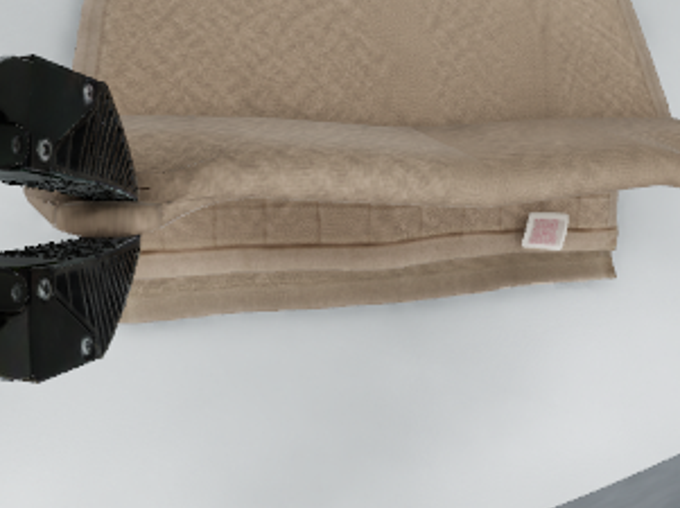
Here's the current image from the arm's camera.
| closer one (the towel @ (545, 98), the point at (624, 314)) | towel @ (545, 98) |
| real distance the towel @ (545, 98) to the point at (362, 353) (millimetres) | 189 |
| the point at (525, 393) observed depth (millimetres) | 437 |
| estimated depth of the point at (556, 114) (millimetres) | 340 |
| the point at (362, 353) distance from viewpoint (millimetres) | 400 |
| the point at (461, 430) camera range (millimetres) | 431 |
